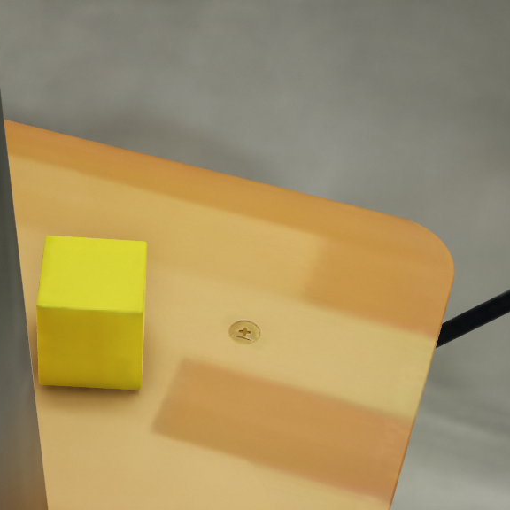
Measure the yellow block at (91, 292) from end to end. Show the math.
Physical size ≈ 4.1 cm
Edge pixels: (86, 386), (94, 238)
Size in pixels = √((94 − 86)² + (386 − 238)²) = 148 px
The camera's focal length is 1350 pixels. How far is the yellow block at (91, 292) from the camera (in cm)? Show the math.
Depth = focal length × physical size / size in pixels = 1350 × 4.1 / 148 = 37.4 cm
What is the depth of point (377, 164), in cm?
131.8
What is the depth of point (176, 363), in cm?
38.2
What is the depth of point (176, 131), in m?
1.341
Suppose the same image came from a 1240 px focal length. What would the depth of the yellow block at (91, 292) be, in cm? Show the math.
Depth = focal length × physical size / size in pixels = 1240 × 4.1 / 148 = 34.4 cm
